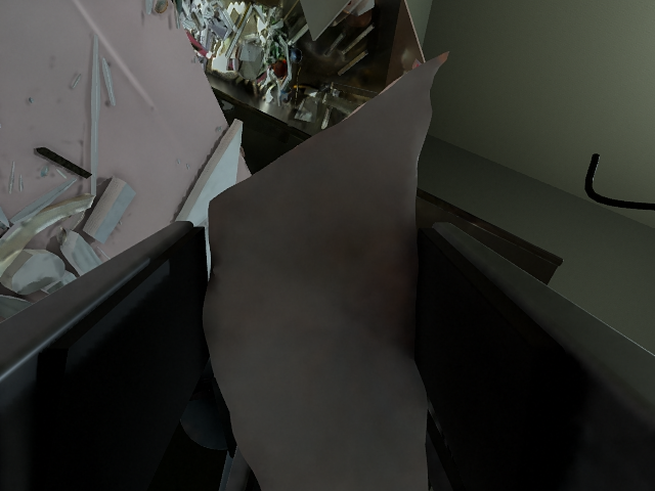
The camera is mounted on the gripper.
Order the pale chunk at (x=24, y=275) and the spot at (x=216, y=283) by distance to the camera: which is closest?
the spot at (x=216, y=283)
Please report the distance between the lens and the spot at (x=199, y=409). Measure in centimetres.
approx. 20.1 cm
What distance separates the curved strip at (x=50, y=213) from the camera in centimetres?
approx. 33.7 cm
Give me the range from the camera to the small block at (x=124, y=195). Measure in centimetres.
approx. 38.8 cm
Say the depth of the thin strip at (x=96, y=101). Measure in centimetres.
approx. 32.9 cm
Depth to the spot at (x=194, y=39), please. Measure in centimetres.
approx. 130.8 cm
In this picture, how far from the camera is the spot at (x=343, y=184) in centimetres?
approx. 8.5 cm
